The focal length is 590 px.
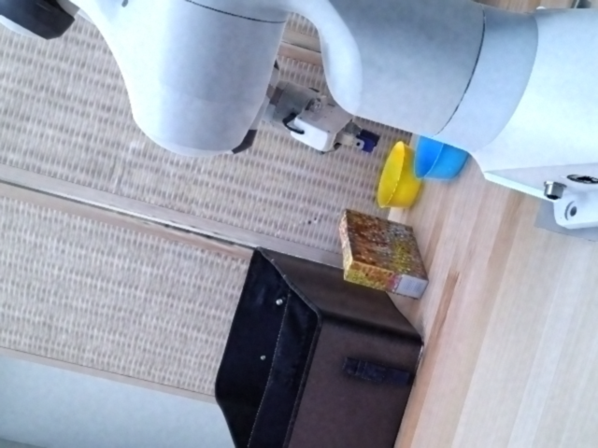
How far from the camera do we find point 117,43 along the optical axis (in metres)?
0.452

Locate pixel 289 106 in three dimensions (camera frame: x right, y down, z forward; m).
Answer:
(-0.017, -0.205, 1.034)

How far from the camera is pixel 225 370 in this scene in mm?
1138

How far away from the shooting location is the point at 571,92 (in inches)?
15.49

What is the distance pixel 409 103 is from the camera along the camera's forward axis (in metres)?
0.440

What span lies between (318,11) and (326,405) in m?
0.524

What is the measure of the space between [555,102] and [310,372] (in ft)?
1.570

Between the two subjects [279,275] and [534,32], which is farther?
[279,275]

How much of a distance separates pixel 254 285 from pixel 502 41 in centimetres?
76.8

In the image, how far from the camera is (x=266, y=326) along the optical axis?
113.4cm

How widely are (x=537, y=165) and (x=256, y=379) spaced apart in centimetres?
83.3

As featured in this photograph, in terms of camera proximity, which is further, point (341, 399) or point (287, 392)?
point (287, 392)

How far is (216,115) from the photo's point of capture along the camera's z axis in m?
0.448

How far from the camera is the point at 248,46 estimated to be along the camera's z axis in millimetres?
428

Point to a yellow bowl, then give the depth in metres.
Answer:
(399,192), 0.960 metres

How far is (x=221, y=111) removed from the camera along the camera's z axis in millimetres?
447

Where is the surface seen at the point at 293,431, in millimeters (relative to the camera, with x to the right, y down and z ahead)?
(-7, 269, 764)

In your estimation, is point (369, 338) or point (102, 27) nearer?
point (102, 27)
